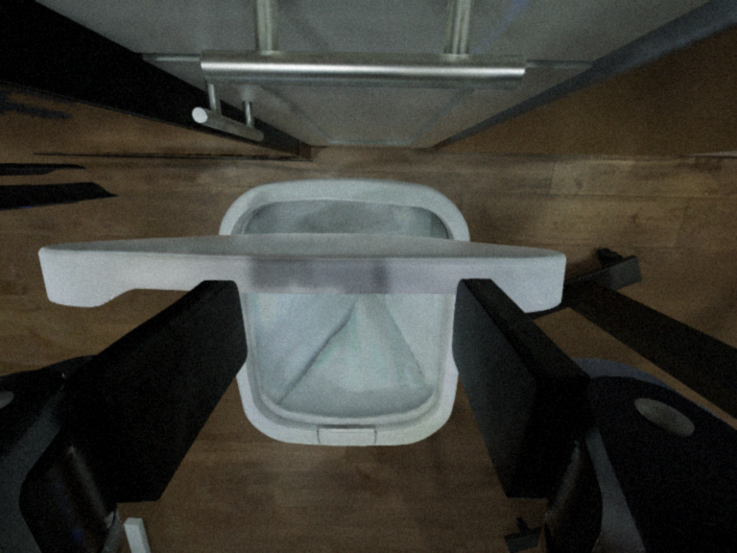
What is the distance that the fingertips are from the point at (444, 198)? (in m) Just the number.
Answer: 0.309
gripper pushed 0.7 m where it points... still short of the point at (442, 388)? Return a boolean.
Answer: false
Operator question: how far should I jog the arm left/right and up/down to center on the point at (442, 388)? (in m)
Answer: right by 0.109, down by 0.257
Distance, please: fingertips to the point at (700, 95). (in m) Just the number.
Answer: 0.353
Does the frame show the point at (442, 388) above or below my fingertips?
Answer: below
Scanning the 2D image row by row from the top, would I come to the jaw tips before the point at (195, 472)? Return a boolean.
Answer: true
